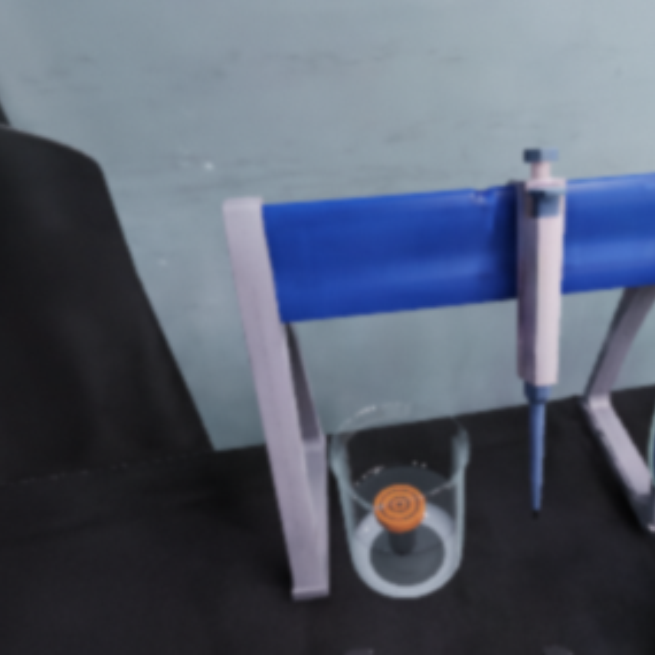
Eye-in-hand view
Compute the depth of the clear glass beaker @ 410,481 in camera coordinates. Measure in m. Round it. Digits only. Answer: 0.43
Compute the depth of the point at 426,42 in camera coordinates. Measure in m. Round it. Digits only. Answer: 0.65
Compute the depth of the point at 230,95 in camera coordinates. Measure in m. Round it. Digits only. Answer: 0.67
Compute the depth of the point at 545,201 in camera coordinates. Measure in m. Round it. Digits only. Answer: 0.30
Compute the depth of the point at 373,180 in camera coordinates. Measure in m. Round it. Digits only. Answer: 0.73
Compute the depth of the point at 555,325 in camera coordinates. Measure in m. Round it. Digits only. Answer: 0.32
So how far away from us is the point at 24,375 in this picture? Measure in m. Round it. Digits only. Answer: 0.55
